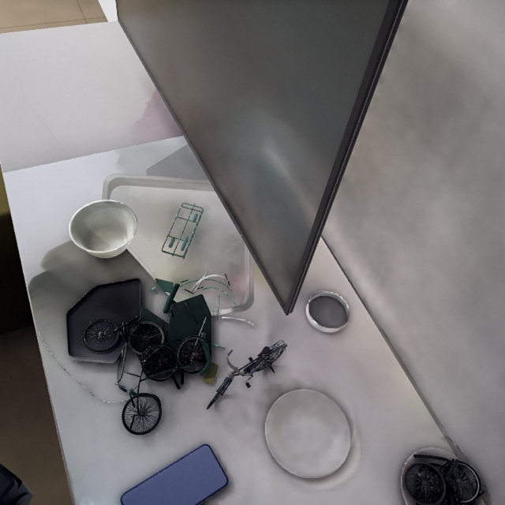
For the empty plate at pixel column 292, row 436, the width is 15 cm.
